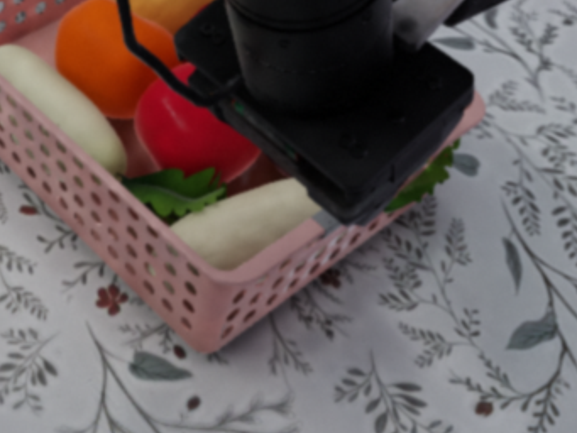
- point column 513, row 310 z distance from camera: 611 millimetres
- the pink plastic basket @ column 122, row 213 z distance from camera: 526 millimetres
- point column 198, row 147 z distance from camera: 567 millimetres
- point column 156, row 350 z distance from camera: 550 millimetres
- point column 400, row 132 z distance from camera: 378 millimetres
